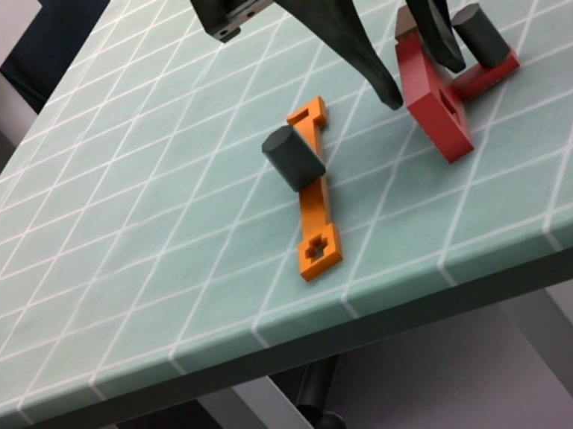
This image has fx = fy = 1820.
1. What distance is the dark grey octagonal cylinder seen at x=283, y=150 from the camera at?
0.787 m, roughly.
2. What distance is the spot at x=68, y=33 from the camera at?
2.228 m, roughly.
3. What distance is the spot at x=471, y=94 from the camera at?
0.771 m, roughly.
4. What distance is the spot at x=117, y=6 from the camera at?
1.211 m, roughly.
5. What distance is the spot at x=492, y=9 from the camera at?
0.830 m, roughly.
6. What distance is the spot at x=332, y=87 from the camera at?
0.879 m, roughly.
